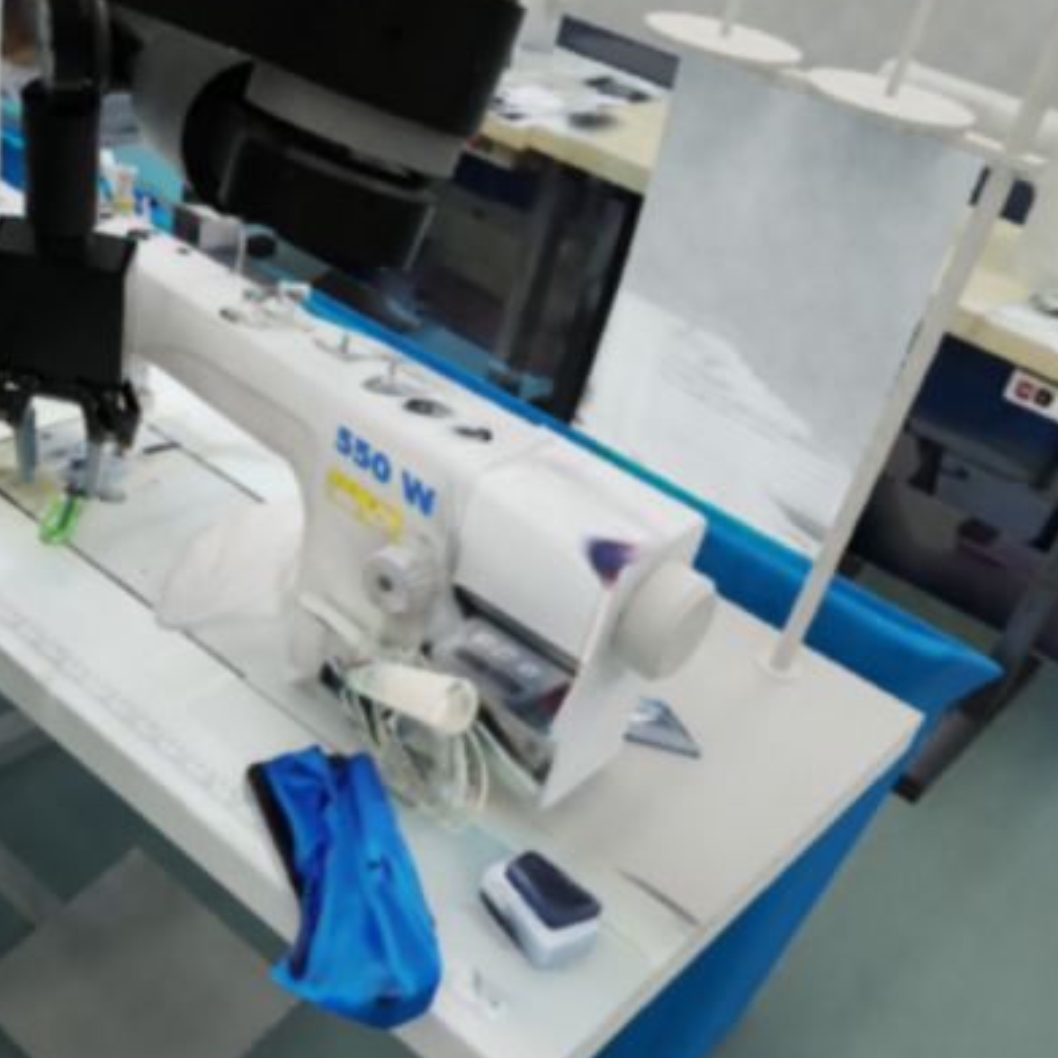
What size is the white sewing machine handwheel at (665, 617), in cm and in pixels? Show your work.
Physical span ~ 7.0 cm
Edges: (631, 669), (696, 572)
Span in pixels = sqrt((696 - 631)**2 + (669 - 572)**2) = 117 px
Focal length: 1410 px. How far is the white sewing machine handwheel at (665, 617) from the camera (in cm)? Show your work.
Depth = focal length * physical span / span in pixels = 1410 * 7.0 / 117 = 84.4 cm
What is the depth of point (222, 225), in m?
1.108
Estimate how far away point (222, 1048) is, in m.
1.511
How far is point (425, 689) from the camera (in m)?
0.874
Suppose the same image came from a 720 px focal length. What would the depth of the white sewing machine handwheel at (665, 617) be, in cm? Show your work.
Depth = focal length * physical span / span in pixels = 720 * 7.0 / 117 = 43.1 cm
